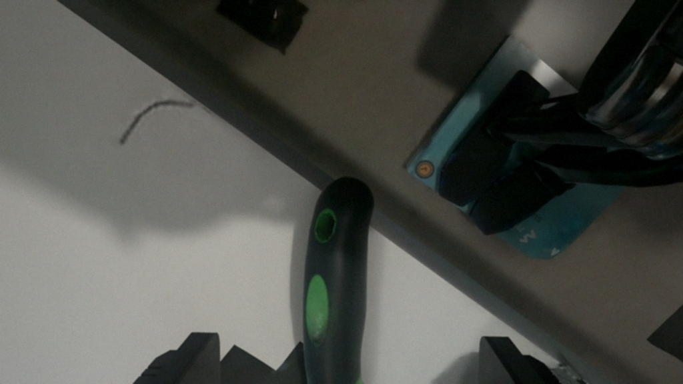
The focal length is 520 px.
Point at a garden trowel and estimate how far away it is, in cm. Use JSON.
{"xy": [348, 239], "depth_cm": 22.7}
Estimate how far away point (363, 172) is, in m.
1.038
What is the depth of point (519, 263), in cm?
105.7
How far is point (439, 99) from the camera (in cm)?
97.5
